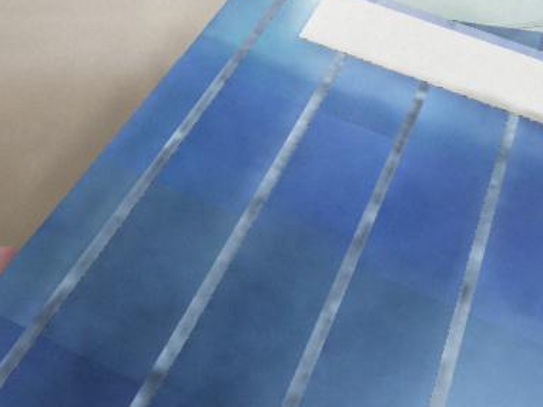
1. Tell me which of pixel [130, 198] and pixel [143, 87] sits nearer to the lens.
Pixel [130, 198]
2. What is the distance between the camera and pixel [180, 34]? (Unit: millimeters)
Around 166 mm
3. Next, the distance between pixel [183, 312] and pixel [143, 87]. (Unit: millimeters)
Around 91 mm
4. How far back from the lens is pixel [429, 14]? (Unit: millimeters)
Around 123 mm
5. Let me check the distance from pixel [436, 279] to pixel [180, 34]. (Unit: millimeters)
Around 112 mm
